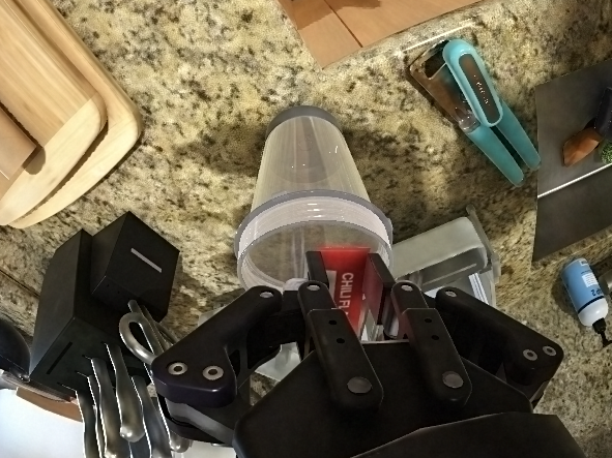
The kitchen scissors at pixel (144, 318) are located nine inches from the end effector's fingertips.
